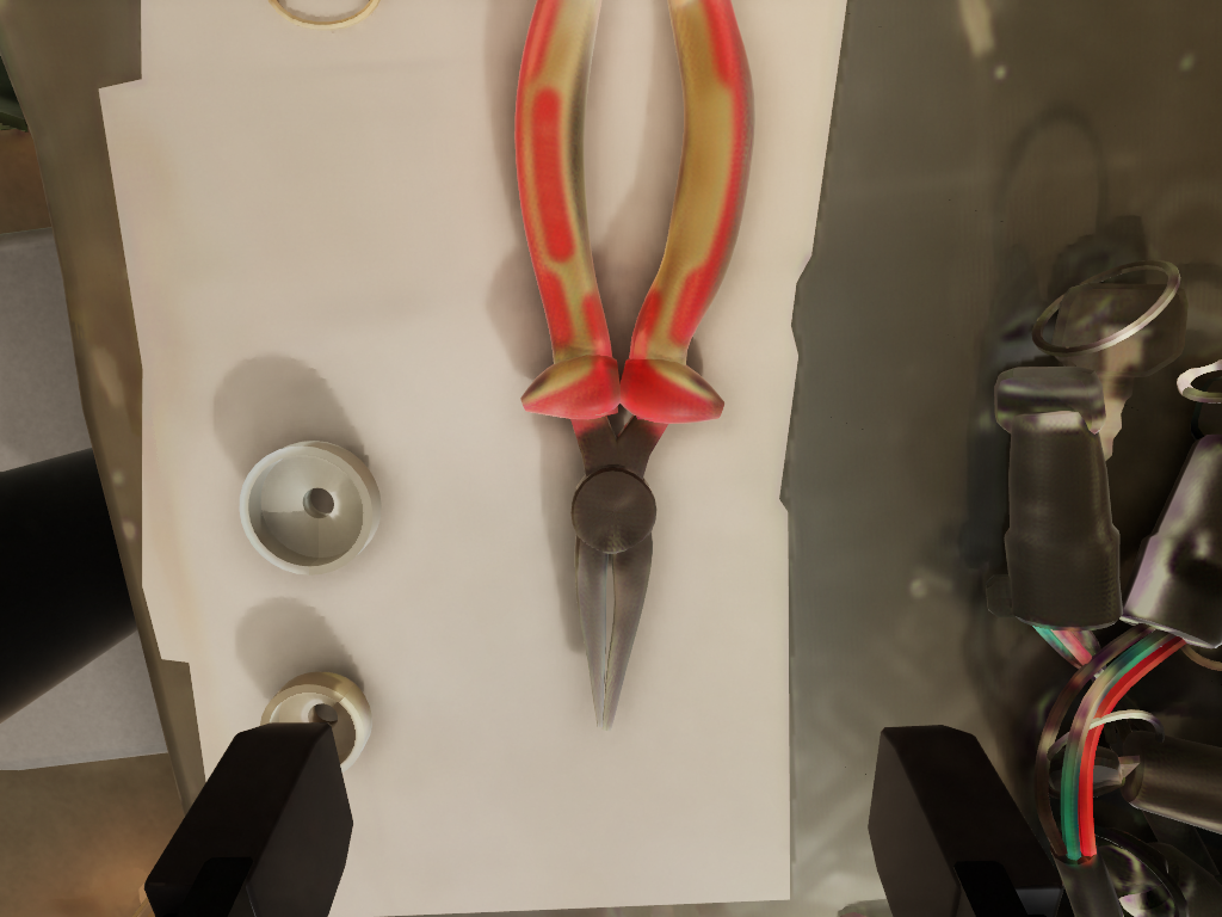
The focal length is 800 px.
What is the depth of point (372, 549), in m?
0.190
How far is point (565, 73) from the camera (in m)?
0.158
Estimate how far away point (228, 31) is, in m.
0.168
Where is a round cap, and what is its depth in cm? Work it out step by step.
Location: (287, 500)
Edges: (248, 539), (373, 476)
Apparent size = √((373 − 248)² + (539 − 476)²) = 140 px
Real size ≈ 3.0 cm
Depth = focal length × real size ÷ apparent size = 800 × 3.0 ÷ 140 = 17.1 cm
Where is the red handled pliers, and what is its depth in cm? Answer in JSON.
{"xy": [726, 99], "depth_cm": 15.8}
